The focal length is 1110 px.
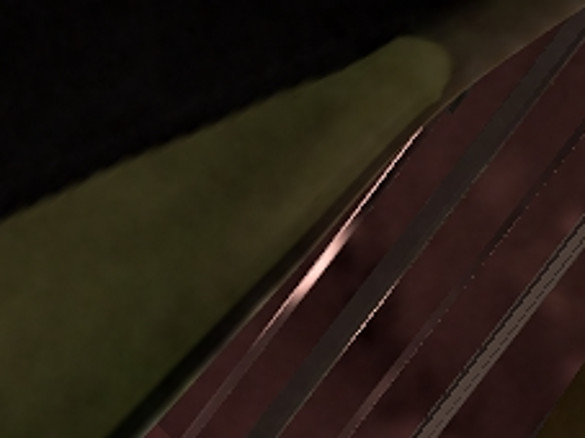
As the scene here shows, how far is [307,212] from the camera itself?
0.100m

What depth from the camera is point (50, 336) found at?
0.081 m

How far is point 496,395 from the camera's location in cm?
66.8

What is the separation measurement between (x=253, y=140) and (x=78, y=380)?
0.076 feet

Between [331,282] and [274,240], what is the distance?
0.661 m

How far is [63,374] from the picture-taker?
0.275ft

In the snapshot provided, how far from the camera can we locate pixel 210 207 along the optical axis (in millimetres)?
85

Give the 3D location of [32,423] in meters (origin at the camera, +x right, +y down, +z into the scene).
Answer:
(-0.020, 0.016, 0.084)

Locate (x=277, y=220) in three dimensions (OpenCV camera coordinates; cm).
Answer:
(-0.1, 0.0, 9.4)

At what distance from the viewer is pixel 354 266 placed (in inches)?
29.65

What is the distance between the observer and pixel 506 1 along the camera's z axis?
0.093m

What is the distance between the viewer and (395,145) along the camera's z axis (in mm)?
110

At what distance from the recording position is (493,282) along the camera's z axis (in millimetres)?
701

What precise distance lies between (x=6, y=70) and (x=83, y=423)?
1.18 inches

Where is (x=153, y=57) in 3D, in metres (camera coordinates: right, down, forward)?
(-0.010, -0.011, 0.078)
